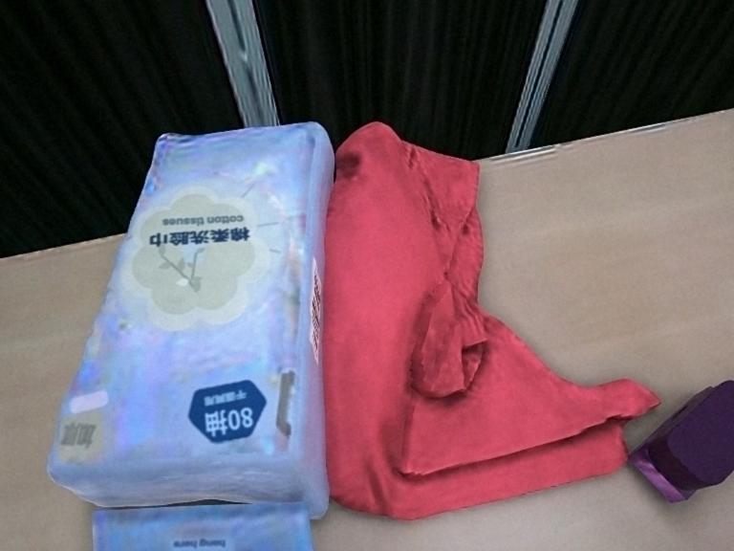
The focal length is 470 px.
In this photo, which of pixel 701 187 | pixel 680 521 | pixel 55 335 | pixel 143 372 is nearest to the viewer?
pixel 143 372

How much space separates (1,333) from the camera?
31.8 centimetres

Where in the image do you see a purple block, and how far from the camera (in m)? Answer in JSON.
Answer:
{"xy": [670, 464], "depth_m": 0.235}

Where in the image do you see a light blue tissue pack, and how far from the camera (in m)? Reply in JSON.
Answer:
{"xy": [205, 237], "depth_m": 0.254}

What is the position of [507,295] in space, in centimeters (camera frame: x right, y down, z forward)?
(9.7, 1.4, 32.2)

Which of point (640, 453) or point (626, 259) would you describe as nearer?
point (640, 453)

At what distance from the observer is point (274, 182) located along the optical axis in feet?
0.900

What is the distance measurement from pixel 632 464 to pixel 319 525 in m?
0.177

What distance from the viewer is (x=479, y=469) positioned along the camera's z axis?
0.258 m

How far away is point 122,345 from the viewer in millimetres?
220

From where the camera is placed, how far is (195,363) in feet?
0.704

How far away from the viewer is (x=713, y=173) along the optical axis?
14.84 inches

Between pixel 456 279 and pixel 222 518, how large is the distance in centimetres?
19.0

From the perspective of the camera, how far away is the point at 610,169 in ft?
1.256

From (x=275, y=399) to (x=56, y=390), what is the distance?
0.597 ft

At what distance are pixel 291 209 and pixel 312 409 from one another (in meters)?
0.110

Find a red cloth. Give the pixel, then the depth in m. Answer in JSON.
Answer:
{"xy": [408, 294], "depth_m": 0.267}

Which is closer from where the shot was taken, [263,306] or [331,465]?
[263,306]

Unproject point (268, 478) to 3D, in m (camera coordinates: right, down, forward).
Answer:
(-0.044, 0.091, 0.210)

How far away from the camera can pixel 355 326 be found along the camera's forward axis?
268 millimetres
